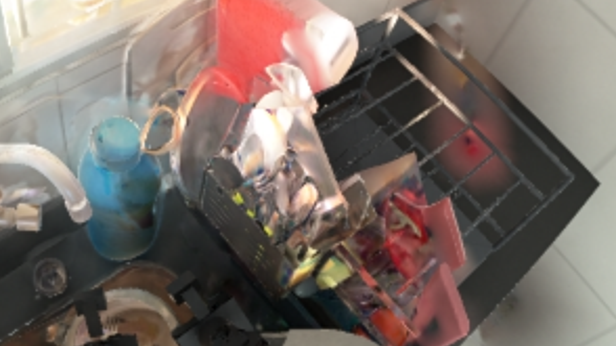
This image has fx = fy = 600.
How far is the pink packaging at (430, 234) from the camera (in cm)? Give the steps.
Real size ≈ 11.2 cm
Edges: (387, 247), (458, 226)
Size in pixels = √((458 - 387)² + (247 - 226)²) = 74 px
Depth = focal length · real size / size in pixels = 600 · 11.2 / 74 = 90.8 cm
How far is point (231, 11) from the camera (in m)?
0.768
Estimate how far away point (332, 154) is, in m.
1.179
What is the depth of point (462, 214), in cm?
116.1
